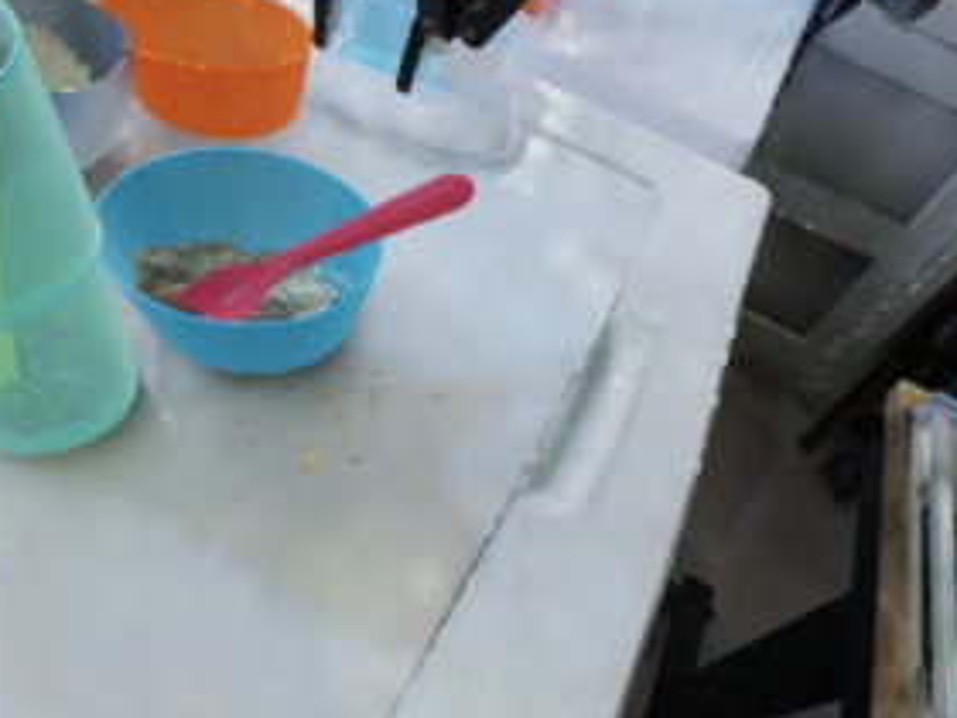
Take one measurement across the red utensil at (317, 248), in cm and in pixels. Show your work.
Actual size ≈ 14.5 cm
Edges: (195, 310), (468, 174)
Size in the image = sqrt((468 - 195)^2 + (310 - 174)^2) = 305 px
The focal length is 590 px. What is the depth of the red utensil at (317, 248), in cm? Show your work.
Depth = focal length * actual size / size in the image = 590 * 14.5 / 305 = 28.0 cm
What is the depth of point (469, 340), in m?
0.328
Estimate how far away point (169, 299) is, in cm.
27.3
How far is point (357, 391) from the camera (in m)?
0.289
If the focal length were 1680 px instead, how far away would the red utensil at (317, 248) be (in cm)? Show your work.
Depth = focal length * actual size / size in the image = 1680 * 14.5 / 305 = 79.9 cm
